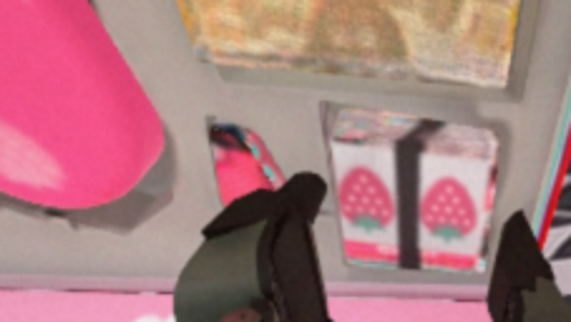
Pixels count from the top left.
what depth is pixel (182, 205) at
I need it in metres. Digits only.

0.159

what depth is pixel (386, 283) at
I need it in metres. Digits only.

0.157

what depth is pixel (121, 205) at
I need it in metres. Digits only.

0.188

